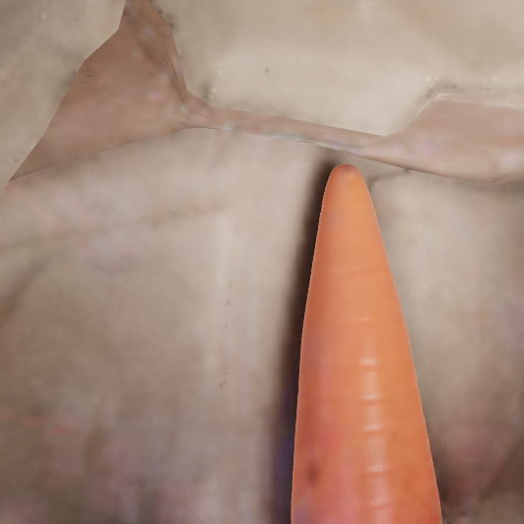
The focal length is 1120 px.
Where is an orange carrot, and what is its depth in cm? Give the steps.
Pixel: (366, 426)
Opposite edges: (296, 422), (423, 415)
Size in pixels = sqrt((423 - 296)**2 + (422 - 415)**2) = 127 px
Physical size ~ 2.4 cm
Depth = focal length * physical size / size in pixels = 1120 * 2.4 / 127 = 21.2 cm
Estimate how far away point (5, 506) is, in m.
0.218
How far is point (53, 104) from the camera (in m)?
0.125
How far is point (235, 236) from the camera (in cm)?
21.8
